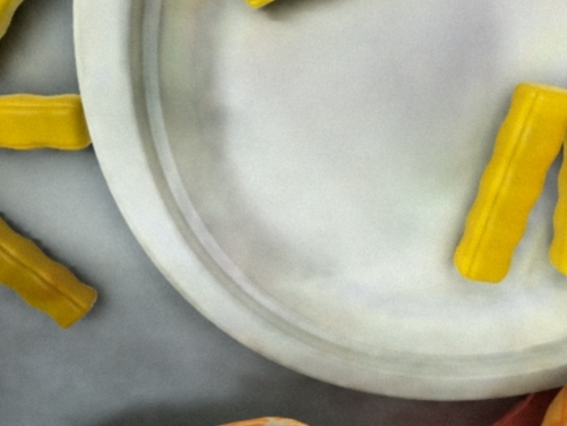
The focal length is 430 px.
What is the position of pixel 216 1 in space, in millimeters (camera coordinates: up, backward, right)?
(47, -92, -15)

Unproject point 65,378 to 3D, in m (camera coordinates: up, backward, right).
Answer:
(-0.057, -0.155, -0.075)

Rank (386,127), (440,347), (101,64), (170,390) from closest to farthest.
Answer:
(101,64)
(386,127)
(440,347)
(170,390)

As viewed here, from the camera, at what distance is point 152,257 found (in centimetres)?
10.7

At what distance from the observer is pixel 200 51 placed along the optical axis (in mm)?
96

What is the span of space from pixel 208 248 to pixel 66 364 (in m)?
0.081

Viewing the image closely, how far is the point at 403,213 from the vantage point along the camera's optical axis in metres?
0.120

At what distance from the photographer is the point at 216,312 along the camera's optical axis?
114 millimetres

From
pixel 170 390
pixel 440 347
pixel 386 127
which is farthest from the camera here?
pixel 170 390

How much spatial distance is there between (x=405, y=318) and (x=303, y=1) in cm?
9.3

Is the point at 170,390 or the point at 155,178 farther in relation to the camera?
the point at 170,390

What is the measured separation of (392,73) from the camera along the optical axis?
0.101m

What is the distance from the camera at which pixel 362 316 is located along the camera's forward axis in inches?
5.06

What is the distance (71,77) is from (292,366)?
96 millimetres

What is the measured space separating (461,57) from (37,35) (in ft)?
0.332

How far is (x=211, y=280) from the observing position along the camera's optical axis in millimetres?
109

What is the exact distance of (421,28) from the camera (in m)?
0.096

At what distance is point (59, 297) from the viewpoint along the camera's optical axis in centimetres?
12.5

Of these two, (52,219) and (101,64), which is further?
(52,219)

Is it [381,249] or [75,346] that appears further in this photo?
[75,346]

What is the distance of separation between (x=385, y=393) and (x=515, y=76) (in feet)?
0.304

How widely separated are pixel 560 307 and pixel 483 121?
61 mm

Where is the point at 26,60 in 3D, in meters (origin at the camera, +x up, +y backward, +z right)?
(0.037, -0.102, -0.063)
